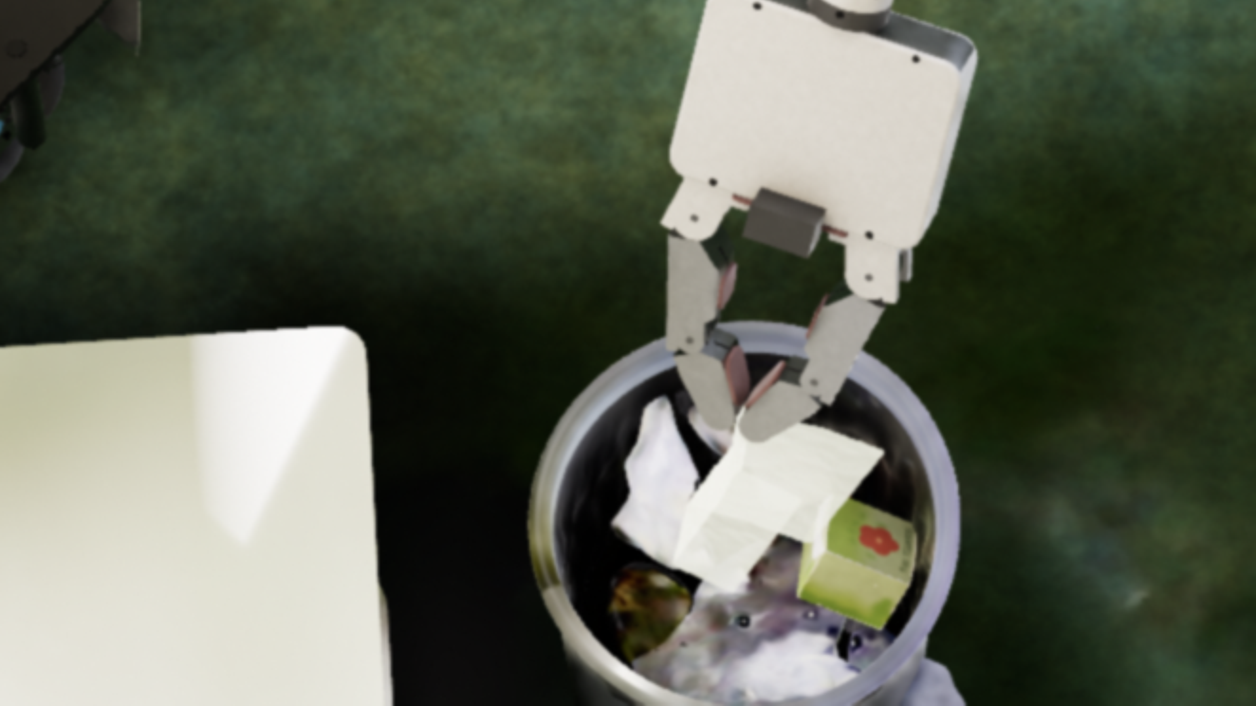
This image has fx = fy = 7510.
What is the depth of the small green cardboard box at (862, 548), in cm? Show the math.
True span: about 7.0 cm
Endpoints: (837, 612), (878, 510)
Span in pixels = sqrt((878 - 837)^2 + (612 - 510)^2) = 110 px
Depth = focal length * true span / span in pixels = 7510 * 7.0 / 110 = 477.9 cm
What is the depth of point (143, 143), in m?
4.979
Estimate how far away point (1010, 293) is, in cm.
492.3
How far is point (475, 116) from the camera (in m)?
4.985
